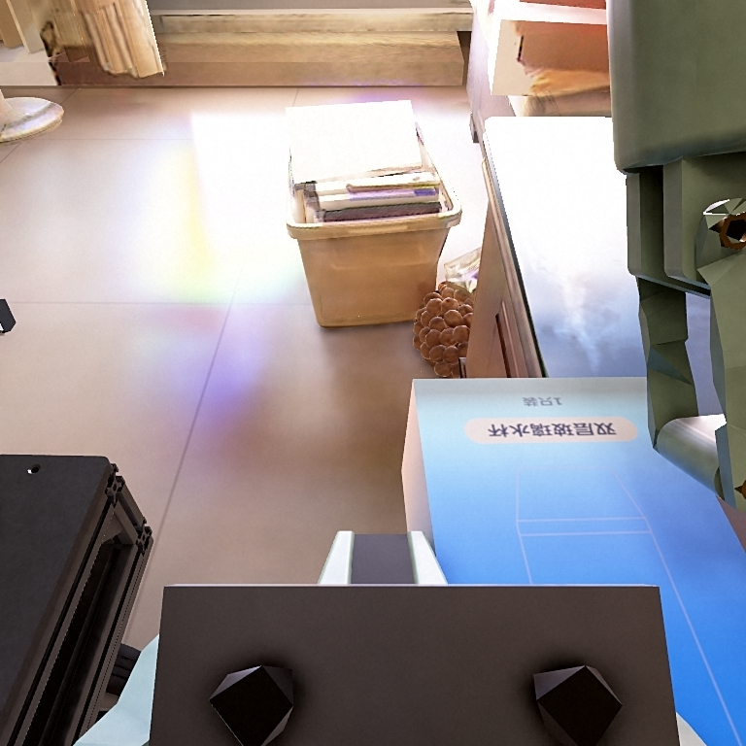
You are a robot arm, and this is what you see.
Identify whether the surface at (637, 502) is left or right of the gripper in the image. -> right
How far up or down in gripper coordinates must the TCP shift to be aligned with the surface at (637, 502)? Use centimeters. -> 1.7 cm up
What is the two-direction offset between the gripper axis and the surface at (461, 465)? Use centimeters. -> 2.2 cm right / 2.5 cm up
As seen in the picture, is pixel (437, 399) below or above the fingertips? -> above
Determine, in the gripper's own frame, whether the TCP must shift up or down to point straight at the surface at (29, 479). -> down
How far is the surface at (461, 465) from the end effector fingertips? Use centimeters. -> 3.6 cm
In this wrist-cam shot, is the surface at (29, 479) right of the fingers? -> no
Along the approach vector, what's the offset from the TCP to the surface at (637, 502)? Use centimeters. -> 0.7 cm
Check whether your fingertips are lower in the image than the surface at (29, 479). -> yes
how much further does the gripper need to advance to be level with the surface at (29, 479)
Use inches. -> 12.8 in
